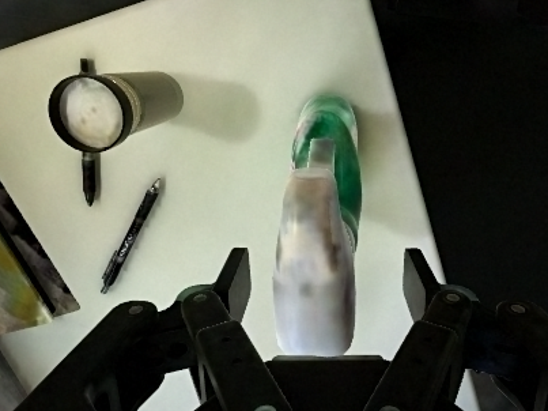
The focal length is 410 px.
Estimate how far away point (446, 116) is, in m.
1.341
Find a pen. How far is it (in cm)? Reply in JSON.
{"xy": [89, 192], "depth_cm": 40.1}
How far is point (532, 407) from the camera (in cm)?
11.9
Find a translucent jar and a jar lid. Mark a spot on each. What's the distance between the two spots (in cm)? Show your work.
Translucent jar: at (150, 108), depth ≈ 31.3 cm
Jar lid: at (82, 120), depth ≈ 28.2 cm
Offset in the image plane ≈ 3.6 cm
Depth offset = 31.3 - 28.2 = 3.1 cm
Total distance = √(offset in the image plane² + depth offset²) = √(3.6² + 3.1²) = 4.8 cm
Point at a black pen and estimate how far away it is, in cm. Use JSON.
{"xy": [133, 229], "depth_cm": 41.2}
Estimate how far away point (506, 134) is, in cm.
135.7
